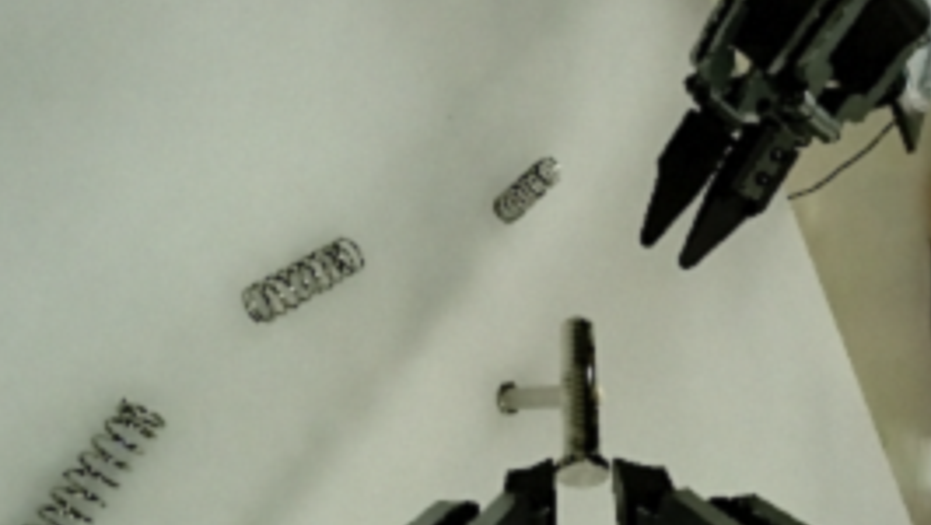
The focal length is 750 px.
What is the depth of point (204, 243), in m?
0.28
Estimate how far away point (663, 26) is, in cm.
58.1
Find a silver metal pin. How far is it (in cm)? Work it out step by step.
Pixel: (575, 330)
Edges: (581, 315), (581, 490)
Apparent size = 490 - 315 = 175 px
Real size ≈ 6.0 cm
Distance = focal length * real size / apparent size = 750 * 6.0 / 175 = 25.7 cm
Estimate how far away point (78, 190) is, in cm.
24.5
